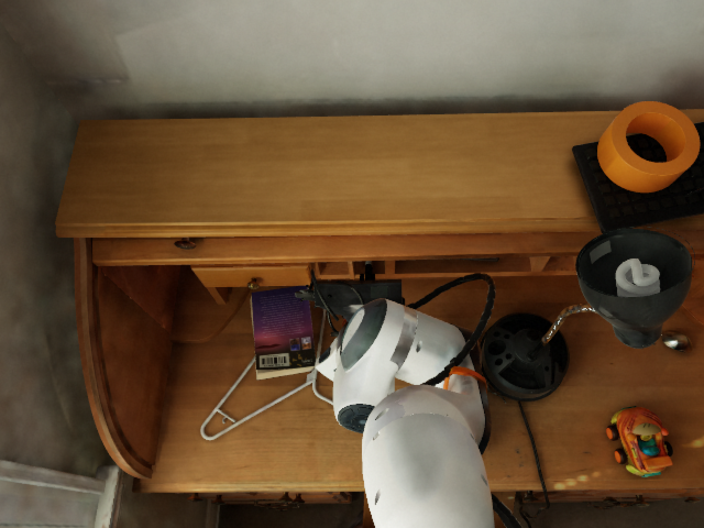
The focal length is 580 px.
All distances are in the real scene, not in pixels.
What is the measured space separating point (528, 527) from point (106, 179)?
1416 mm

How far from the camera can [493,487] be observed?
106.0 centimetres

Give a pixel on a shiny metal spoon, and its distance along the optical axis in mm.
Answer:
(668, 337), 1141 mm

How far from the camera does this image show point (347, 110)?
953 millimetres

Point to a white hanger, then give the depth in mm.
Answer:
[311,375], 1158 mm

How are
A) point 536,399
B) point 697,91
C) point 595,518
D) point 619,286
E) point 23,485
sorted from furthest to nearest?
point 595,518 → point 536,399 → point 697,91 → point 23,485 → point 619,286

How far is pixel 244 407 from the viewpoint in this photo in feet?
3.754

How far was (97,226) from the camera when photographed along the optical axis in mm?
854

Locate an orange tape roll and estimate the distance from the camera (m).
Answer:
(666, 128), 0.799 m

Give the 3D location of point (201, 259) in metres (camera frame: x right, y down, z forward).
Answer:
(-0.226, -0.007, 0.880)

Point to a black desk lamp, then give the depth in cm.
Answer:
(627, 292), 70.0 cm

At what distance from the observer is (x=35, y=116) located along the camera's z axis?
876 millimetres

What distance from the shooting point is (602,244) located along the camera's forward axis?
74.0 cm

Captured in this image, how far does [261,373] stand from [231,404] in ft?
0.480

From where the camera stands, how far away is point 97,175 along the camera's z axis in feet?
2.904

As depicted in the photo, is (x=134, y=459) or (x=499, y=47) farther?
(x=134, y=459)

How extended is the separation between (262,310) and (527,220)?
0.528m

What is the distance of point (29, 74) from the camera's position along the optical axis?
2.826 ft

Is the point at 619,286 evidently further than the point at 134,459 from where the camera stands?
No

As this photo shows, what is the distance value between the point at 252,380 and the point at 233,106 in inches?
21.10

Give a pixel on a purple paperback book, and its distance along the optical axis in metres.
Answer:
(273, 327), 1.086 metres

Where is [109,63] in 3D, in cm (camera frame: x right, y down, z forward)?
(-35.7, -29.6, 86.5)

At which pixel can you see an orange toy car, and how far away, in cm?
[639,428], 102.4 cm
